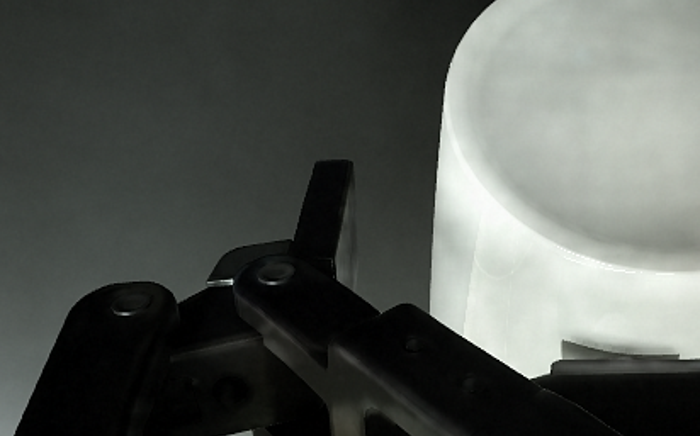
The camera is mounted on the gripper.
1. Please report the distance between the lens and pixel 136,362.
Around 10.2 cm
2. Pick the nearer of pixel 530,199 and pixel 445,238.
Pixel 530,199
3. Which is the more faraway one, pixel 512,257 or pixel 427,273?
Pixel 427,273
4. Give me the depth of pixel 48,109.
Around 21.7 cm
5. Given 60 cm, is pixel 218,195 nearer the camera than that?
Yes
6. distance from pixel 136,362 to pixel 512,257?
Around 6.4 cm
